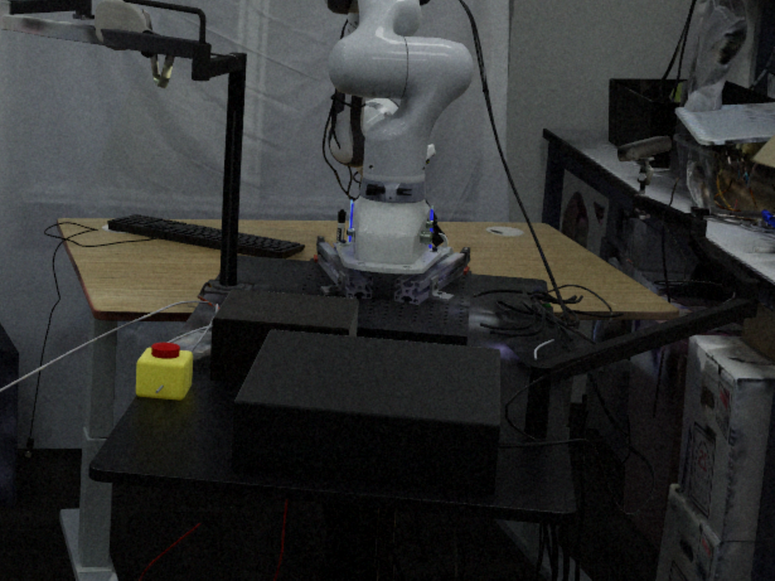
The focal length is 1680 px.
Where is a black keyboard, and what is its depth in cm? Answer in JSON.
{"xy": [214, 236], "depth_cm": 373.8}
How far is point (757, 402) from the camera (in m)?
3.297
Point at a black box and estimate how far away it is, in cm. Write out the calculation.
Location: (371, 432)
Endpoints: (235, 398), (500, 421)
Size in pixels = sqrt((500 - 235)**2 + (421 - 398)**2) = 266 px
True size ~ 32.7 cm
Depth = focal length * true size / size in pixels = 1680 * 32.7 / 266 = 206.5 cm
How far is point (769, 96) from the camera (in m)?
4.717
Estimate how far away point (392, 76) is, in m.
2.885
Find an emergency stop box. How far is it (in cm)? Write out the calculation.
Location: (175, 383)
Endpoints: (161, 398), (166, 343)
Size in pixels = sqrt((166 - 161)**2 + (398 - 343)**2) = 55 px
True size ~ 7.7 cm
Depth = focal length * true size / size in pixels = 1680 * 7.7 / 55 = 235.2 cm
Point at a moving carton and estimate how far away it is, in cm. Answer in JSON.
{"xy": [729, 395], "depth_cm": 332.8}
